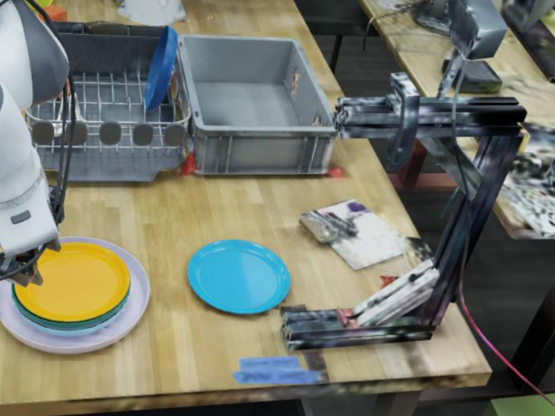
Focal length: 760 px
1. Give the depth of the point at (108, 294) relative to the camera. Reply in plain English.
In camera coordinates, the point at (108, 294) has a depth of 1.18 metres.
2. Which of these two is further from the camera: the point at (531, 288), the white rectangular slab at (356, 232)? Reply in plain English.
As for the point at (531, 288) and the white rectangular slab at (356, 232), the farther away is the point at (531, 288).
3. Please report the distance between the lens and the blue plate at (254, 269). Reply in plain English.
From where the picture was taken, the blue plate at (254, 269) is about 1.33 metres away.
4. Camera distance of the point at (481, 283)? Reply in plain English.
The camera is separated from the point at (481, 283) by 2.50 metres.
5. i need the depth for the point at (122, 63)
Reply in plain English.
The distance between the camera and the point at (122, 63) comes out to 1.66 metres.
6. How far apart, point to point, are the white rectangular slab at (356, 232) and the blue plate at (254, 269)? Reply in plain English.
The straight-line distance between the white rectangular slab at (356, 232) and the blue plate at (254, 269) is 0.23 metres.
7. please estimate depth for the point at (132, 286)
Reply in plain English.
The point at (132, 286) appears at a camera distance of 1.25 metres.
8. Judging from the image, how far is the point at (11, 265) from the point at (122, 63)? Reply in plain English.
Taking depth into account, the point at (11, 265) and the point at (122, 63) are 0.84 metres apart.
